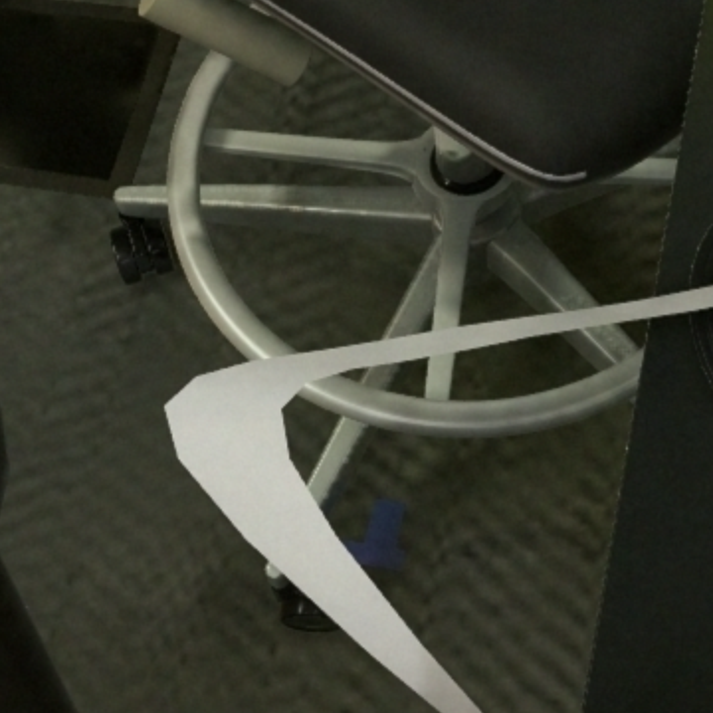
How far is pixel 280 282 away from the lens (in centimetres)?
155.9

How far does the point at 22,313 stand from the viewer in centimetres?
157.0

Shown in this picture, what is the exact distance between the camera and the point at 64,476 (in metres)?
1.487

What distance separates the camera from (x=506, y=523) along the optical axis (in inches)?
56.23

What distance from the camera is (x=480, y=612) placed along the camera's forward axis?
4.575 ft

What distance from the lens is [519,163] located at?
0.723 meters

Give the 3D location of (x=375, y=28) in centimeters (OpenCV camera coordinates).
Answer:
(0.9, -15.4, 73.7)

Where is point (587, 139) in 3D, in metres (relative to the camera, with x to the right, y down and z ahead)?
(0.103, -0.097, 0.710)

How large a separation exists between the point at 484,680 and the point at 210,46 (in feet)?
2.344

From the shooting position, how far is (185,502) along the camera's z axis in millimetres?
1465

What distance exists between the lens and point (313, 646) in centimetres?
139.4

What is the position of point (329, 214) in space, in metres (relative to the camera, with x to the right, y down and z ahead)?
(-0.024, -0.127, 1.408)

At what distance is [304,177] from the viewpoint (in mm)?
1611
